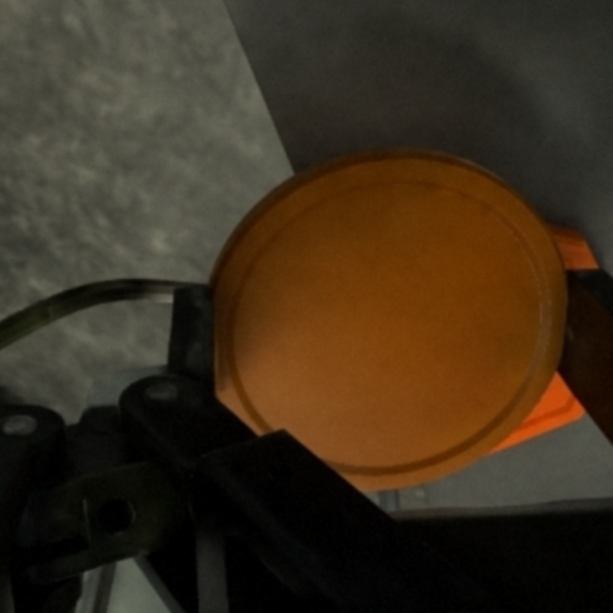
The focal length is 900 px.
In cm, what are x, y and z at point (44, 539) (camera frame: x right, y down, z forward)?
(-3.4, 3.0, 11.6)

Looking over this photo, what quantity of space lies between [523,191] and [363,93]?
40 millimetres

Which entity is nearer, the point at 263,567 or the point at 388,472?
the point at 263,567

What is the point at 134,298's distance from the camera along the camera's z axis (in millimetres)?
178

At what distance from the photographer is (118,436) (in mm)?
121

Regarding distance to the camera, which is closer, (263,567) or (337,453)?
(263,567)

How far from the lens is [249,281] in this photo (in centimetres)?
16.0

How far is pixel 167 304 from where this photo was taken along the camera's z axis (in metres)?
1.240

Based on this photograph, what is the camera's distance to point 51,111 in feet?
3.505

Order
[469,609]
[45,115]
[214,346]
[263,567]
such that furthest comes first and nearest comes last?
[45,115] > [214,346] > [263,567] > [469,609]

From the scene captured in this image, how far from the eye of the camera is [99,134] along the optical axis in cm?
108.8

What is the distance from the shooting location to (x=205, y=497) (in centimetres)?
10.1

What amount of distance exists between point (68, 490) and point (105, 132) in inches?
40.31

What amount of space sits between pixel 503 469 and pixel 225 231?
3.155ft

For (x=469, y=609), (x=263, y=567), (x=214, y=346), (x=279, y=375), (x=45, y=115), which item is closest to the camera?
(x=469, y=609)

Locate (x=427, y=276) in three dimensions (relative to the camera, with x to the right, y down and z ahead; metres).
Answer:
(0.022, -0.005, 0.164)

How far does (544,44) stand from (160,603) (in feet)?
4.061

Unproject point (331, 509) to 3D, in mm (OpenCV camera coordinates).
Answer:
(2, 20, 92)

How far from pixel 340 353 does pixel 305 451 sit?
67 millimetres

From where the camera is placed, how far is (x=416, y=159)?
154mm

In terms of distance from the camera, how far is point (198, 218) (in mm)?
1162

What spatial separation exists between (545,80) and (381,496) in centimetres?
9.5
